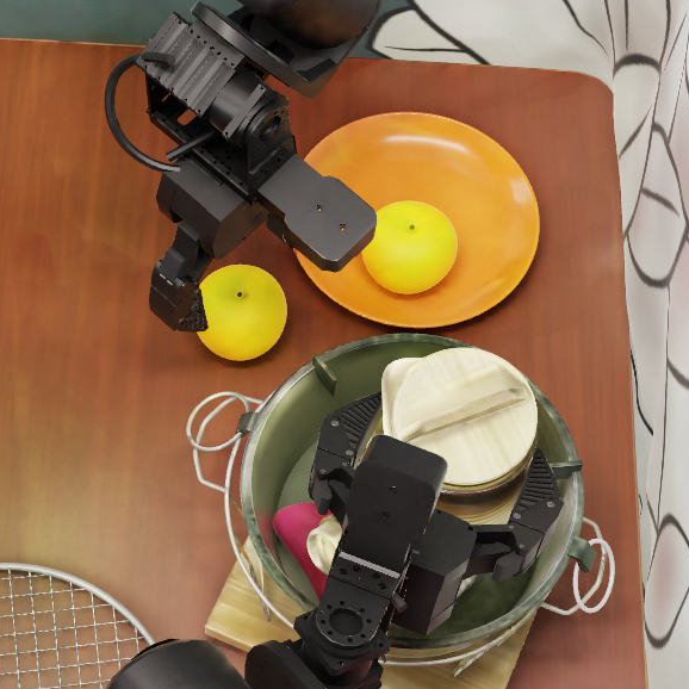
1. How distant is the orange seen at (240, 335) from the round wire grill seen at (99, 593) in metres?
0.22 m
2. What's the camera's distance to the orange seen at (240, 335) in metres?
1.53 m
3. Which one is closer up, point (448, 560) or point (528, 89)?
point (448, 560)
